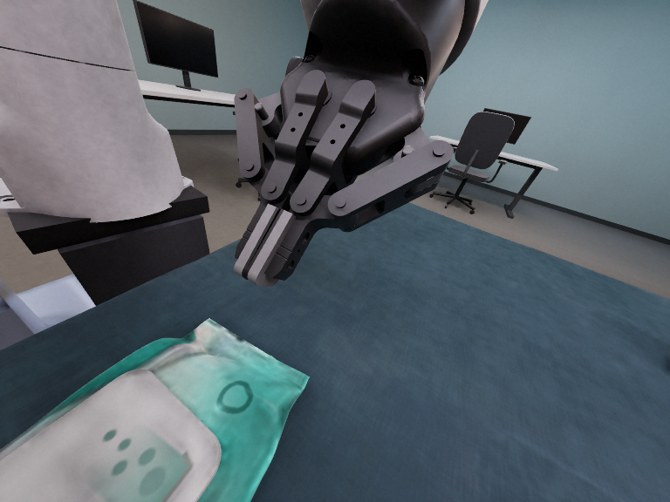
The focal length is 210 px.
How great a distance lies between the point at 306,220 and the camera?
0.339 feet

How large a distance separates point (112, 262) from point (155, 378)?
23.6cm

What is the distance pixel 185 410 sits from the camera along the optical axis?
9.6 centimetres

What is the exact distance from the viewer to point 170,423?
3.61 inches

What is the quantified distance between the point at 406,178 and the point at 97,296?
14.46 inches

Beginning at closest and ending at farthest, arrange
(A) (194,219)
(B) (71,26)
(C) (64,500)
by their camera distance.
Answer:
(C) (64,500)
(B) (71,26)
(A) (194,219)

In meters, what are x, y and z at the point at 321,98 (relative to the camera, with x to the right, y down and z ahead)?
(-0.007, -0.076, 0.107)

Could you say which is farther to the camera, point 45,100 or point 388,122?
point 45,100

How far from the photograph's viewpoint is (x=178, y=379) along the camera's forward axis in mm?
110

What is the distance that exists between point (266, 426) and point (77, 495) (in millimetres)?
62

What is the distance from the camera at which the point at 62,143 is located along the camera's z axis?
19.7 centimetres

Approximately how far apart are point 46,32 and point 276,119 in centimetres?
21.0

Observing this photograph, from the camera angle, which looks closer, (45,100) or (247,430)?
(247,430)

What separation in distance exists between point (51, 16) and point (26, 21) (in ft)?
0.05

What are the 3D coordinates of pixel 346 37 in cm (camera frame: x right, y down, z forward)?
(0.6, -10.4, 10.5)

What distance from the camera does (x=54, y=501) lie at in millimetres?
71

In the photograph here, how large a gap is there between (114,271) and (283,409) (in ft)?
0.94

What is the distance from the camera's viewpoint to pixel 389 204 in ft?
0.35

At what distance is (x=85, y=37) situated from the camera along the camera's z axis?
178 millimetres

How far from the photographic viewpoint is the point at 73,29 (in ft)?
0.56

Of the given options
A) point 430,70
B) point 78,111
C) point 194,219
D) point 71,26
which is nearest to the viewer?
point 430,70

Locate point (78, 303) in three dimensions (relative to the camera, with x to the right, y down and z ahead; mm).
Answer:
(-641, 132, 534)

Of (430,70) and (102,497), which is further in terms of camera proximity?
(430,70)
